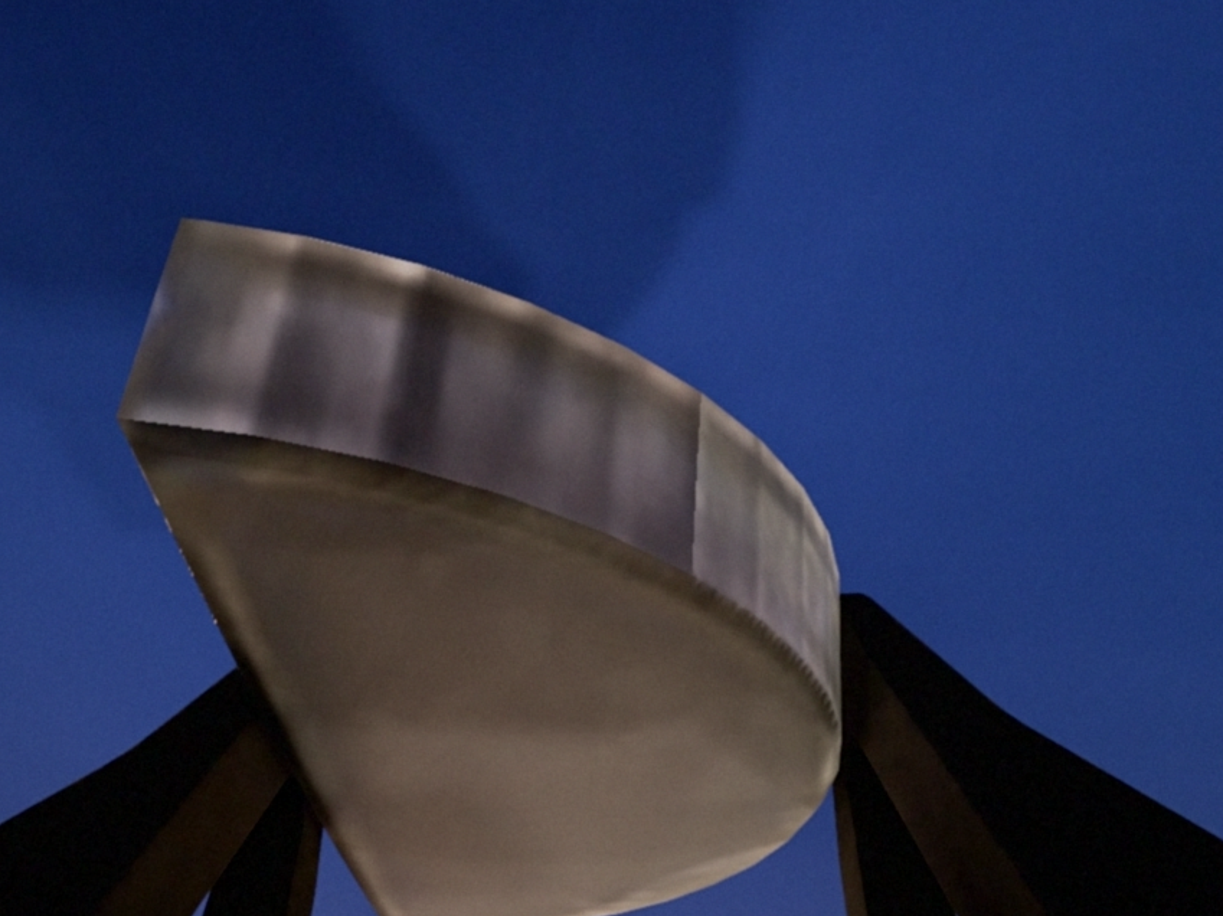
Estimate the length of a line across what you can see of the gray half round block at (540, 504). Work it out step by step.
Real size ~ 4.1 cm
Endpoints: (233, 658), (725, 412)
Size in pixels = sqrt((725 - 233)**2 + (658 - 412)**2) = 550 px
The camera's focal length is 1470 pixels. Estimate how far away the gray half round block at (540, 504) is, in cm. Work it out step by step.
Distance from the camera = focal length * real size / size in pixels = 1470 * 4.1 / 550 = 11.0 cm
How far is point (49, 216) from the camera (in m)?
0.166
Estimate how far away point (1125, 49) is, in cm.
14.4
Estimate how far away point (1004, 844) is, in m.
0.088
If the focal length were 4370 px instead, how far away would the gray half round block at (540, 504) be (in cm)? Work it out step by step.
Distance from the camera = focal length * real size / size in pixels = 4370 * 4.1 / 550 = 32.6 cm
